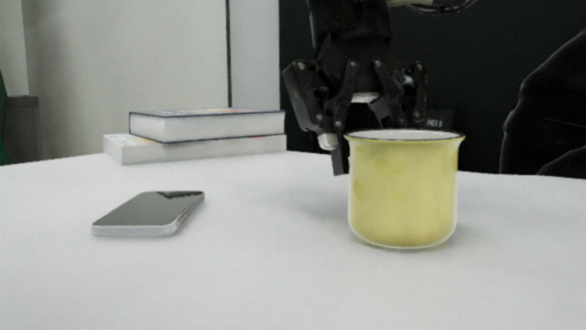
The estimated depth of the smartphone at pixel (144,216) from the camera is 0.47 meters.
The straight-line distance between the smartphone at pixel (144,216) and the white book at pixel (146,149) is 0.39 meters.
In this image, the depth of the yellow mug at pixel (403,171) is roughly 0.39 meters.
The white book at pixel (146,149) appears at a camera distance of 0.84 meters.
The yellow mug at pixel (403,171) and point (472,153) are 0.76 meters apart.
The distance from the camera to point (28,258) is 0.40 meters.
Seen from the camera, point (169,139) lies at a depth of 0.85 meters.
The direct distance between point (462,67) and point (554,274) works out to 0.80 meters.
